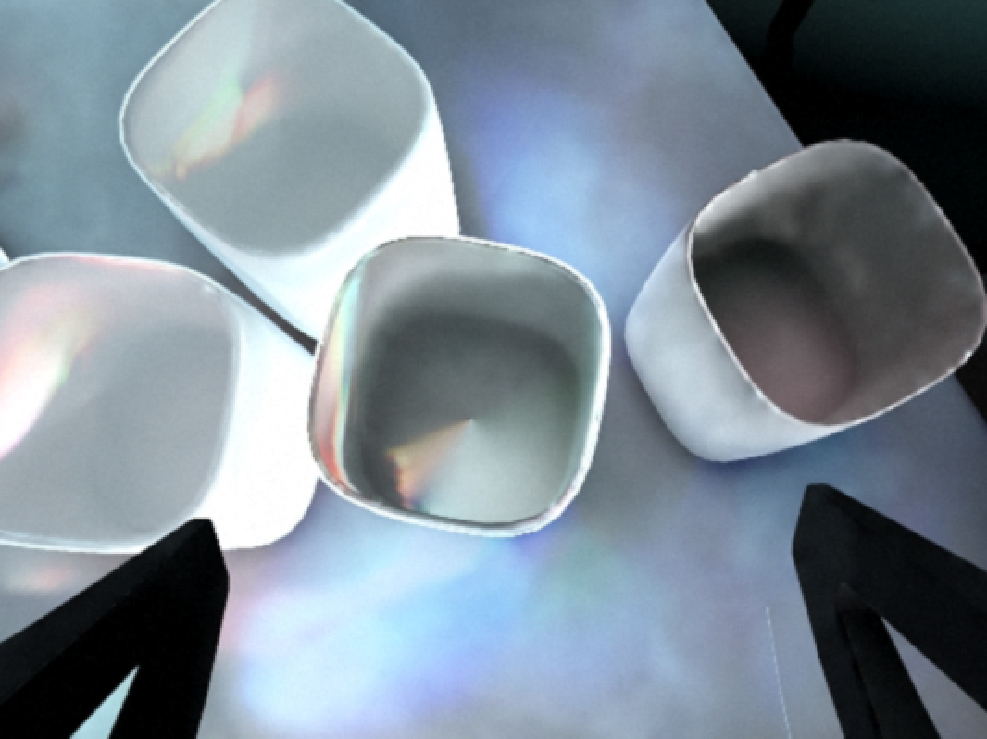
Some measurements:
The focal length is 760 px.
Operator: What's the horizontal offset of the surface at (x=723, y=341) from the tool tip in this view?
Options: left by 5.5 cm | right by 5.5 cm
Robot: right by 5.5 cm
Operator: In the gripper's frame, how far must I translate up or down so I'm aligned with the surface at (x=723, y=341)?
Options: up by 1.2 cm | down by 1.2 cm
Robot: down by 1.2 cm
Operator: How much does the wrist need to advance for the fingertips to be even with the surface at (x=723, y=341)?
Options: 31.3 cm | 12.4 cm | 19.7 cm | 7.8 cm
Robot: 7.8 cm
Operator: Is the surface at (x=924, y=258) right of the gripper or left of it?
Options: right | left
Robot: right
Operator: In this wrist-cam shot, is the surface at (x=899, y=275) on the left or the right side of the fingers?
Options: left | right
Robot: right
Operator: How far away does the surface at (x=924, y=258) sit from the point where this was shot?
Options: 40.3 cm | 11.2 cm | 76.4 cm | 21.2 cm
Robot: 21.2 cm
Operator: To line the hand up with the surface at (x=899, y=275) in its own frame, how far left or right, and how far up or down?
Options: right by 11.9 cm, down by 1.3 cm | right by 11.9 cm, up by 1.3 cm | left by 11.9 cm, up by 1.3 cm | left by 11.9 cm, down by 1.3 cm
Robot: right by 11.9 cm, down by 1.3 cm
